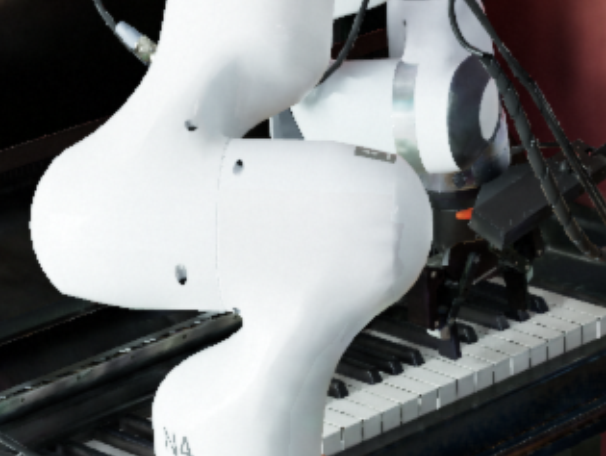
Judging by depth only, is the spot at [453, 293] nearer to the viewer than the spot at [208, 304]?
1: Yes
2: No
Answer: 2: No
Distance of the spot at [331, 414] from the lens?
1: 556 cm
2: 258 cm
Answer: 2: 258 cm
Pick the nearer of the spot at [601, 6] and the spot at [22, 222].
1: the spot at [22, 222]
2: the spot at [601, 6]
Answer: 1: the spot at [22, 222]
